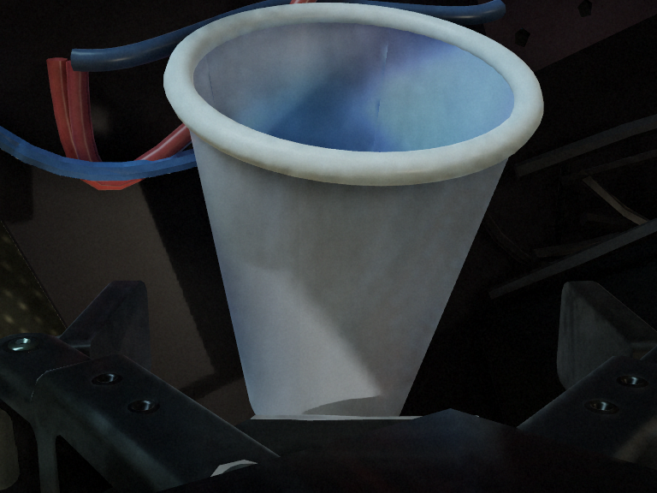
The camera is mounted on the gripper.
### Suppose you drive the end effector forward by 18 mm. Would you still come up short of the blue cable located at (x=38, y=157)? (yes/no)
yes

### Say how far the tool tip is from the spot at (x=102, y=206). Use millimeters.
approx. 92 mm

### How long is a straight line from the fingertips to the spot at (x=20, y=184)? Use millimeters.
approx. 106 mm

### Report the distance the spot at (x=123, y=234) lies ahead of the fingertips along the gripper's heading. Use millimeters.
approx. 59 mm

